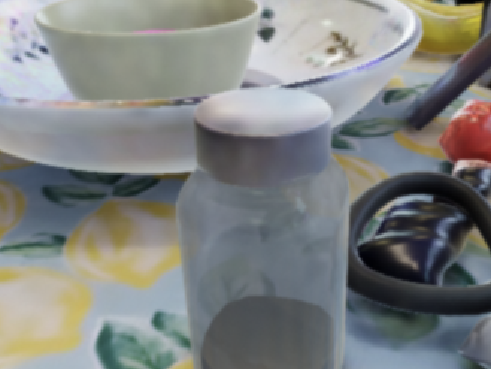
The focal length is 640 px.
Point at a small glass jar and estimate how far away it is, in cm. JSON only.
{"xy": [261, 266], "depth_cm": 18.4}
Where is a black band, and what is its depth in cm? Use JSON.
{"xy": [478, 205], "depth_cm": 29.5}
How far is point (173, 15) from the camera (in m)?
0.483
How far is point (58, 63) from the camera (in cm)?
39.3
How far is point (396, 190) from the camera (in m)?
0.302
